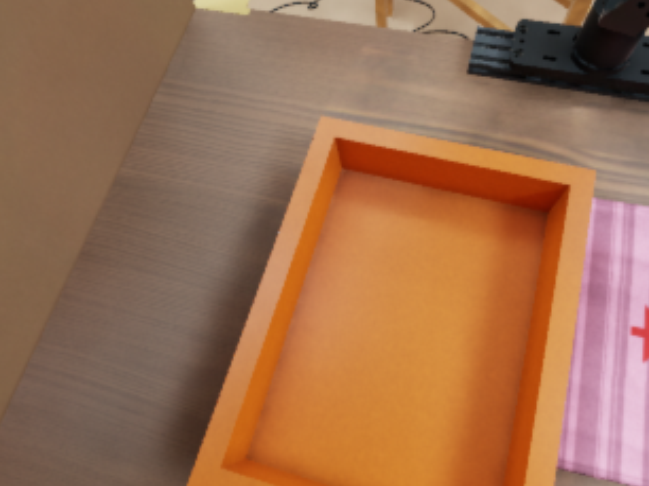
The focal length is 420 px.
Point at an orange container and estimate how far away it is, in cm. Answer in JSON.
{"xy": [416, 251], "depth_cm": 46.5}
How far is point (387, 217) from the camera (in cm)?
47.9
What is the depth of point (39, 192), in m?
0.43
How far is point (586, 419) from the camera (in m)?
0.40
